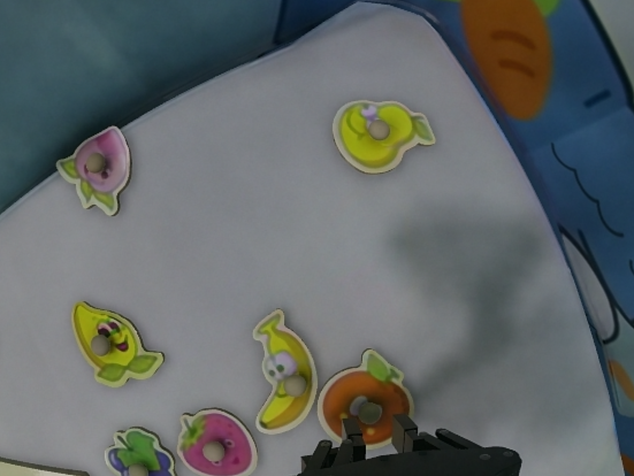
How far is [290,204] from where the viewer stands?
0.210m

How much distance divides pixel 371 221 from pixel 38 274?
21.9 centimetres

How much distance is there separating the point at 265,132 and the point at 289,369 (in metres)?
0.139

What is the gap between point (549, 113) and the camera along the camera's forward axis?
0.719 ft

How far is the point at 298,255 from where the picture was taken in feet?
0.682

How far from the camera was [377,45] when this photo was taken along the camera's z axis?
225 mm

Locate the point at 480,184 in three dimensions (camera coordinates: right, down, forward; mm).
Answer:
(105, -35, 220)

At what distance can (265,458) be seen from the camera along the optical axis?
19.4 cm

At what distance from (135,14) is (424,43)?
0.186 meters

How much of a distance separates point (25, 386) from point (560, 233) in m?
0.428

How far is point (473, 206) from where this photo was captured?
218 mm

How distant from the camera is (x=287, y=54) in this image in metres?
0.219

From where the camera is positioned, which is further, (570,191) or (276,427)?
(570,191)

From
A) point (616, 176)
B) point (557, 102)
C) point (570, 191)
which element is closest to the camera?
point (616, 176)

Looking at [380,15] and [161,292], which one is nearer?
[161,292]

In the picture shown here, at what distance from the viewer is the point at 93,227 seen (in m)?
0.201

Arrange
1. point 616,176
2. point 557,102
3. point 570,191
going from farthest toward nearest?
point 570,191 > point 557,102 > point 616,176

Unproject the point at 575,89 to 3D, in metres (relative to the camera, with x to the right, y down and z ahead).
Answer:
(0.168, -0.097, 0.184)

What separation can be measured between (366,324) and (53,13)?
0.231 m

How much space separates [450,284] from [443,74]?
0.141m

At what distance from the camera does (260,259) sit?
20.6 cm

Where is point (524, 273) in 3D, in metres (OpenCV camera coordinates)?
(0.137, 0.023, 0.217)

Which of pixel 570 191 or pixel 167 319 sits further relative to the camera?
pixel 570 191
